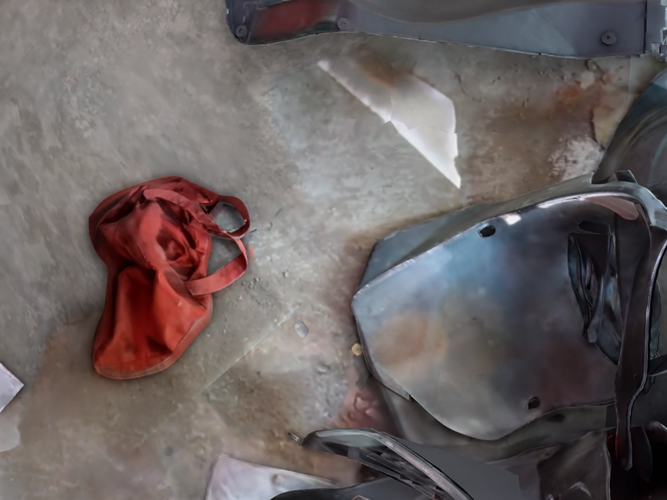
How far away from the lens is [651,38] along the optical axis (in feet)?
7.580

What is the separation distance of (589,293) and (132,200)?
0.591m

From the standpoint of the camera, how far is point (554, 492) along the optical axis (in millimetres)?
2236

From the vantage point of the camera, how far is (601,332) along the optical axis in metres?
2.358

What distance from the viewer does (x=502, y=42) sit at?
7.555 ft

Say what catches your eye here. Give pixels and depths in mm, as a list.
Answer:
- red cloth (151,241): 2321 mm

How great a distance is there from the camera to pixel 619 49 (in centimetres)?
232.6

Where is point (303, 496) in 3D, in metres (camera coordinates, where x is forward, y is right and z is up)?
(2.326, -0.038, -0.310)

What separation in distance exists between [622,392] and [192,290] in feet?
1.849

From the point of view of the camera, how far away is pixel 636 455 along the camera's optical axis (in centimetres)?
220.6

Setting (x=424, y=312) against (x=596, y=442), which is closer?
(x=596, y=442)

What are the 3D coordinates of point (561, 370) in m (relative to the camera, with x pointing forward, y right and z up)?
(2.309, 0.285, -0.150)

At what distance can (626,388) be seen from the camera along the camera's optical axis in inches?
86.56

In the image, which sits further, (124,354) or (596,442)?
(124,354)

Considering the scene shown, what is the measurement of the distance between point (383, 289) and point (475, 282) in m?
0.117

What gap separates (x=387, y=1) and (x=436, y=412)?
0.523 meters

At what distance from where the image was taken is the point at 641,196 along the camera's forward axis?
2.142 meters
